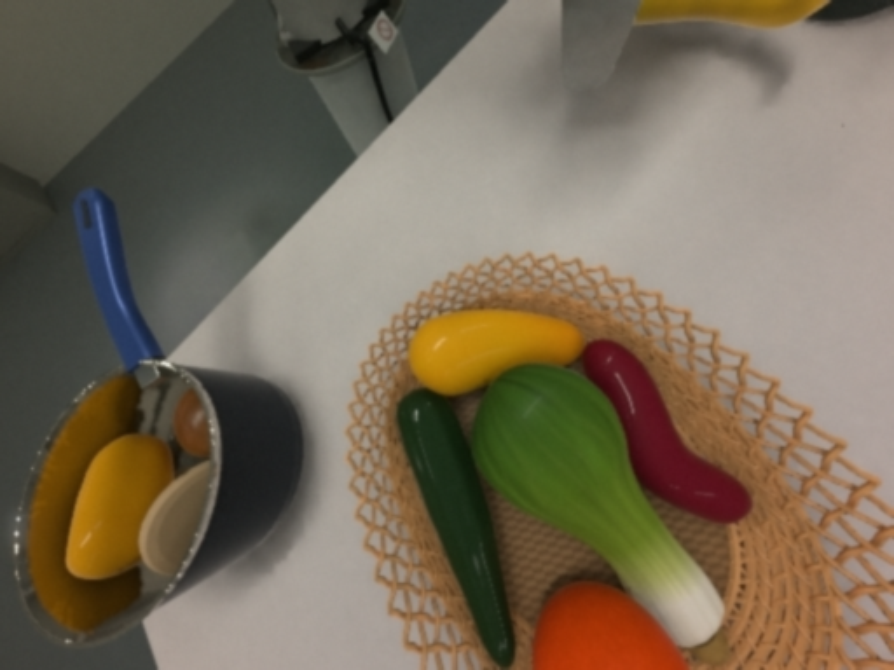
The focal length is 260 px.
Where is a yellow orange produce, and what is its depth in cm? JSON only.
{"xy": [454, 365], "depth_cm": 17.2}
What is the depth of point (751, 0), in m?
0.215
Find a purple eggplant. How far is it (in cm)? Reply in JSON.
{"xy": [615, 374], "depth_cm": 17.0}
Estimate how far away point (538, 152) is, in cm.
26.8
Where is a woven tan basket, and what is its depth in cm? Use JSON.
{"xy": [723, 574], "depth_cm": 16.1}
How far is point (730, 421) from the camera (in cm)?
15.7
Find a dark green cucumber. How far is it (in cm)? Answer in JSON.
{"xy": [437, 445], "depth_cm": 17.5}
